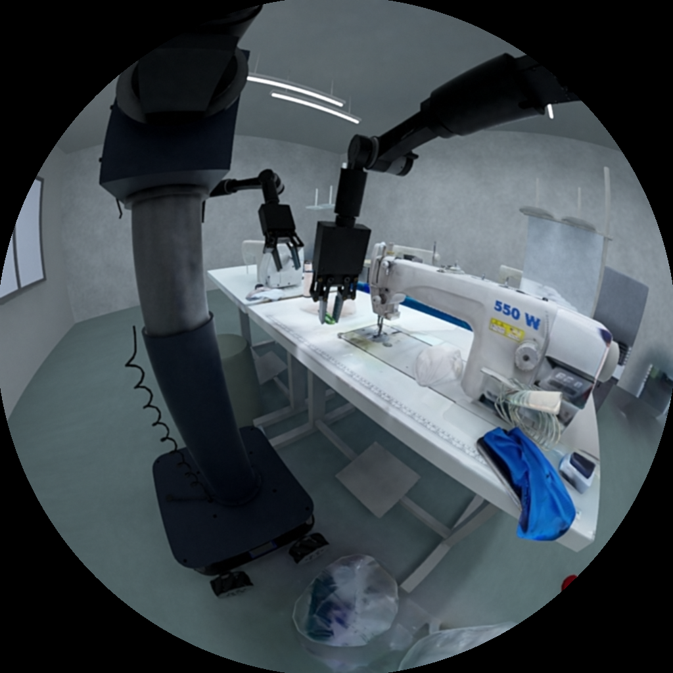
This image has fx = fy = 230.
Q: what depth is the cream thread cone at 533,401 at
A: approx. 25.9 centimetres
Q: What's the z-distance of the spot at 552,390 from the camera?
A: approx. 25.6 centimetres
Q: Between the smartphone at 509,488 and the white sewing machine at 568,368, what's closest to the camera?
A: the smartphone
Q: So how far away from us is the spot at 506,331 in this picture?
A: approx. 32.8 centimetres
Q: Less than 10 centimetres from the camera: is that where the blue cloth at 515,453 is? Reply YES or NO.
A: NO
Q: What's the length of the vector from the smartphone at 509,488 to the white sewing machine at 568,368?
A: approx. 20.7 centimetres
